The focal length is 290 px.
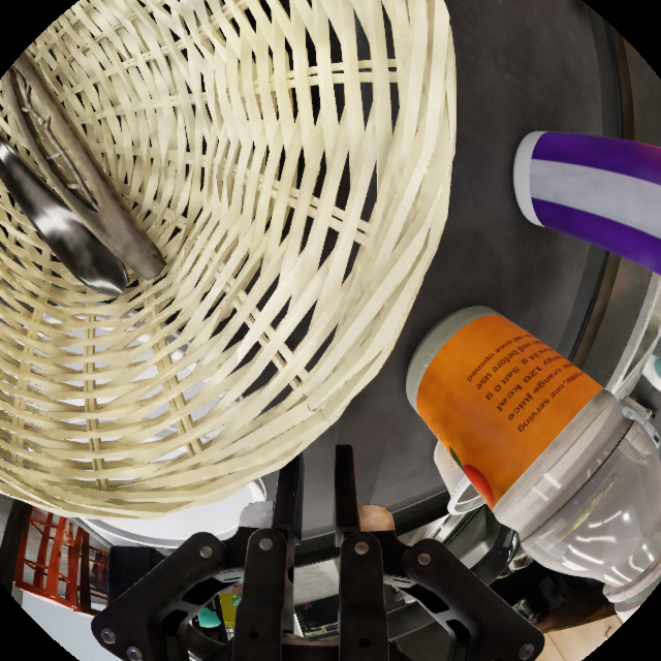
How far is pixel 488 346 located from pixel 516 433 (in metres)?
0.03

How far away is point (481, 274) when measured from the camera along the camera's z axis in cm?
11.4

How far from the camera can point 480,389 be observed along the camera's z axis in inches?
3.35

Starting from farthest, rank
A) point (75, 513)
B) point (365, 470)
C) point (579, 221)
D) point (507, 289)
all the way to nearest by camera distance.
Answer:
1. point (365, 470)
2. point (507, 289)
3. point (579, 221)
4. point (75, 513)

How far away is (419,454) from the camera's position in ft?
0.56

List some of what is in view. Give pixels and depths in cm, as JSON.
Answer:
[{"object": "fork", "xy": [117, 215], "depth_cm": 4.8}, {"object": "spoon", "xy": [66, 245], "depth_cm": 4.8}, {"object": "wicker basket", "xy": [418, 136], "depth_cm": 3.0}]

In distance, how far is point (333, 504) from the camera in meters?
0.17

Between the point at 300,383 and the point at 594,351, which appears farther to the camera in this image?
the point at 594,351

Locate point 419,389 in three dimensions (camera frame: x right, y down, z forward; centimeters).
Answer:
(3.7, 2.4, 11.2)

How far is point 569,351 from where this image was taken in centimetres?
19.4

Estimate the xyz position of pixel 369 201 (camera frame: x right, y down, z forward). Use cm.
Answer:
(1.2, -4.1, 8.5)

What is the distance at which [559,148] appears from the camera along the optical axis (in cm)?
6.8

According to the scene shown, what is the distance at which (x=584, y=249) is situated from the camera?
0.448 ft

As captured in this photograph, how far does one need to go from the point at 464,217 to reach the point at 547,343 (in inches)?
5.48

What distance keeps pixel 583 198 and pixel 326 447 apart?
6.16 inches

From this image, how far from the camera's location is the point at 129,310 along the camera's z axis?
64 millimetres

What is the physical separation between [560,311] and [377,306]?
0.20 metres

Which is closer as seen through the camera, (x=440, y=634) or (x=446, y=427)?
(x=446, y=427)
